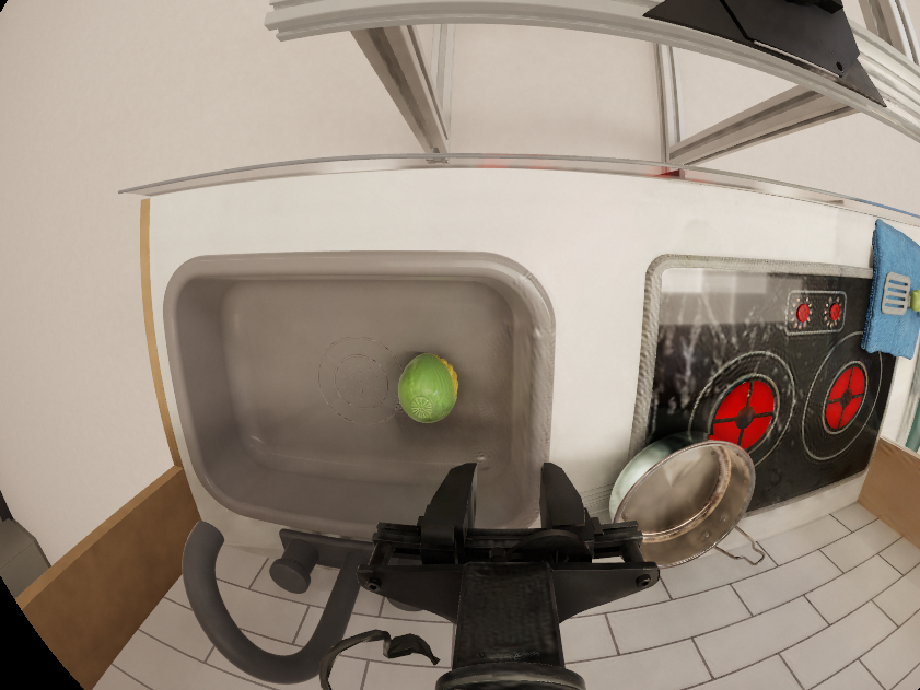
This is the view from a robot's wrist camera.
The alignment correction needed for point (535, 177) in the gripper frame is 1.5 cm right and 14.2 cm up.
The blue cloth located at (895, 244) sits 34.8 cm from the gripper's fingertips.
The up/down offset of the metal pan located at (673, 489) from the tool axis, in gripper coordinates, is 4.4 cm down.
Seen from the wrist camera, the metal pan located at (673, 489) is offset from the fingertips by 10.9 cm right.
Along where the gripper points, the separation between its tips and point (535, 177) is 4.6 cm.
